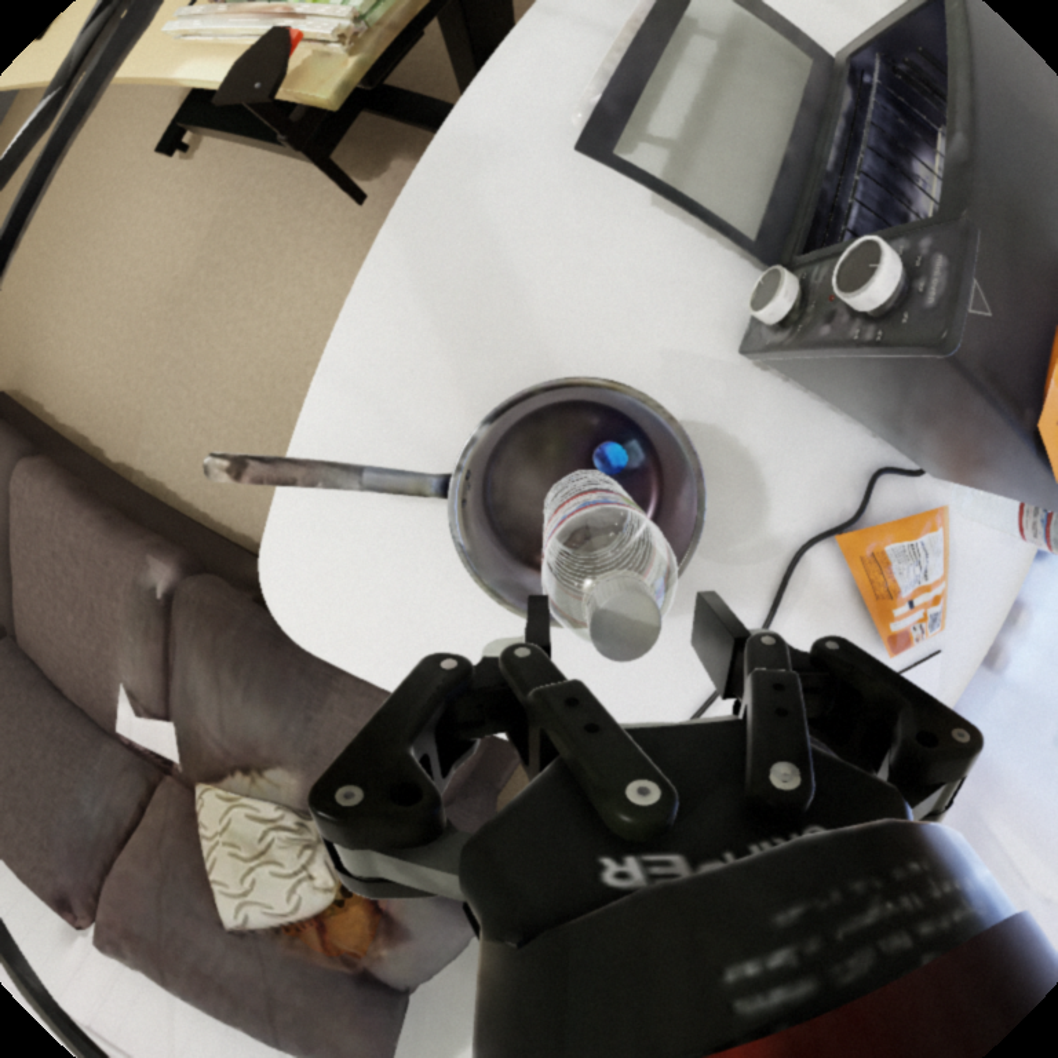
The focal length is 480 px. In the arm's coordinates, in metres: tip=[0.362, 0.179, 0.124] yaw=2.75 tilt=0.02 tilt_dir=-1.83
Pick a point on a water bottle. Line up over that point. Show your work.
Water bottle: at (584, 536)
Going straight down, the gripper lands at: (609, 585)
Error right in the image ≈ -0.010 m
Error up in the image ≈ 0.020 m
Image right, in the arm's axes = (cos(yaw), sin(yaw)) = (cos(2.75), sin(2.75)) = (-0.924, 0.382)
Image up, in the arm's axes = (-sin(yaw), cos(yaw)) = (-0.382, -0.924)
Move = error right · image right + error up · image up = -0.010 · (-0.924, 0.382) + 0.020 · (-0.382, -0.924) = (0.002, -0.022) m
Target = tip + move = (0.362, 0.179) + (0.002, -0.022) = (0.364, 0.157) m
Length of the move = √(0.002² + (-0.022)²) = 0.022 m
Lined up before the move (within 0.02 m)? 0.022 ≥ 0.02, so no
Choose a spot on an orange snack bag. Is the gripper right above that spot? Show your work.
Orange snack bag: at (883, 559)
Going straight down, the gripper lands at: (609, 585)
Error right in the image ≈ 0.281 m
Error up in the image ≈ -0.045 m (measured in the arm's xy plane; from this camera angle, the point appears above the landing spot)
Image right, in the arm's axes = (cos(yaw), sin(yaw)) = (cos(2.75), sin(2.75)) = (-0.924, 0.382)
Image up, in the arm's axes = (-sin(yaw), cos(yaw)) = (-0.382, -0.924)
Move = error right · image right + error up · image up = 0.281 · (-0.924, 0.382) + (-0.045) · (-0.382, -0.924) = (-0.242, 0.149) m
Target = tip + move = (0.362, 0.179) + (-0.242, 0.149) = (0.120, 0.328) m
Length of the move = √((-0.242)² + 0.149²) = 0.284 m
Lined up (within 0.02 m)? 0.284 ≥ 0.02, so no
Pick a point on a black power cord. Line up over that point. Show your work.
Black power cord: at (883, 471)
Going straight down, the gripper lands at: (609, 585)
Error right in the image ≈ 0.276 m
Error up in the image ≈ 0.032 m
Image right, in the arm's axes = (cos(yaw), sin(yaw)) = (cos(2.75), sin(2.75)) = (-0.924, 0.382)
Image up, in the arm's axes = (-sin(yaw), cos(yaw)) = (-0.382, -0.924)
Move = error right · image right + error up · image up = 0.276 · (-0.924, 0.382) + 0.032 · (-0.382, -0.924) = (-0.267, 0.076) m
Target = tip + move = (0.362, 0.179) + (-0.267, 0.076) = (0.095, 0.255) m
Length of the move = √((-0.267)² + 0.076²) = 0.278 m
Lined up before the move (within 0.02 m)? 0.278 ≥ 0.02, so no
